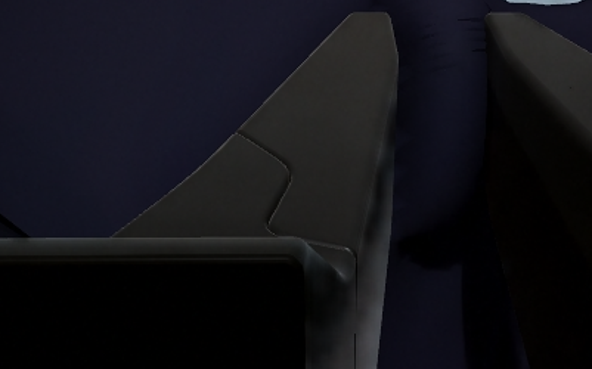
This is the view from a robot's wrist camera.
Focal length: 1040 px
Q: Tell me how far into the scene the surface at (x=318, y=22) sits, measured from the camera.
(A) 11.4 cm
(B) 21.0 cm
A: A
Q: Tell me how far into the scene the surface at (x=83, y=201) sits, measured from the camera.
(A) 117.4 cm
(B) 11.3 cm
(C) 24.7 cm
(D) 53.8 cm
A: B
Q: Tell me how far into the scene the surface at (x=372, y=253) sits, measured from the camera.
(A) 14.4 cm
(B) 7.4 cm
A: B
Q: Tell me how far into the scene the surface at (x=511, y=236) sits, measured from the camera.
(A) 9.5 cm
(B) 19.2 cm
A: A
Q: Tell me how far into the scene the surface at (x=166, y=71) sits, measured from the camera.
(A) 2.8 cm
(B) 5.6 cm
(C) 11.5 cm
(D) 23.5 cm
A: C
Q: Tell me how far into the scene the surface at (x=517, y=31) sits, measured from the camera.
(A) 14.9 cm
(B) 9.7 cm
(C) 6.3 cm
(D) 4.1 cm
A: B
